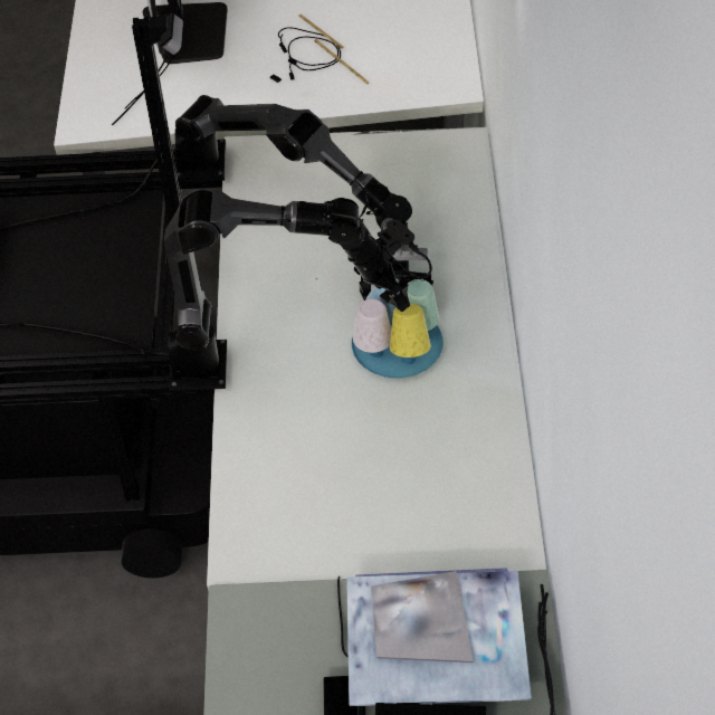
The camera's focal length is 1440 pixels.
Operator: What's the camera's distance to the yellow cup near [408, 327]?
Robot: 2.79 m
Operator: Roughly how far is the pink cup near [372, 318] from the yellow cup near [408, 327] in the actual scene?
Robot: 0.07 m
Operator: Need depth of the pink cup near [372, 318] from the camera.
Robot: 2.79 m
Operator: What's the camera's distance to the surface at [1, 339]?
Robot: 2.99 m
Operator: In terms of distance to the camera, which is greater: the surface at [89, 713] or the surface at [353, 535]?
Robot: the surface at [89, 713]
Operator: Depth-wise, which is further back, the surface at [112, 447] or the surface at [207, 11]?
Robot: the surface at [207, 11]
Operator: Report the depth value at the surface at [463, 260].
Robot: 3.07 m
